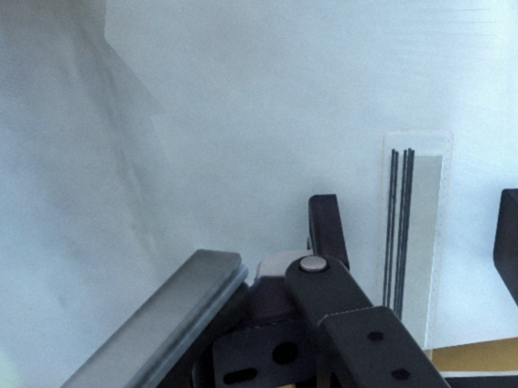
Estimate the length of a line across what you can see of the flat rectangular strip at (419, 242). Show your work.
Physical size ≈ 1.7 cm
Opposite edges: (378, 239), (442, 245)
Size in the image = √((442 − 378)² + (245 − 239)²) = 64 px
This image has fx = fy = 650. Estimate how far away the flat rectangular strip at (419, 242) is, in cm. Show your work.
Distance = focal length × physical size / size in the image = 650 × 1.7 / 64 = 17.3 cm
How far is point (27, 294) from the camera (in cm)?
18.1
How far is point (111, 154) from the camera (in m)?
0.163
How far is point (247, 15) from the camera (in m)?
0.148
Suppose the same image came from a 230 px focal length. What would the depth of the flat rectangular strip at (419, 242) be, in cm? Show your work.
Distance = focal length × physical size / size in the image = 230 × 1.7 / 64 = 6.1 cm
